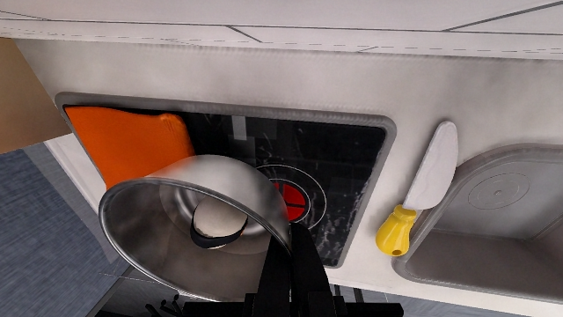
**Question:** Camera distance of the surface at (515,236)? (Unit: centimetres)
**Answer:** Approximately 23.1 centimeters

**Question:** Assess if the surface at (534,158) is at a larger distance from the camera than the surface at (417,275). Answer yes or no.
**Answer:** No

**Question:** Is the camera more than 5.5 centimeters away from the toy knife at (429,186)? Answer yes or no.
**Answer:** Yes

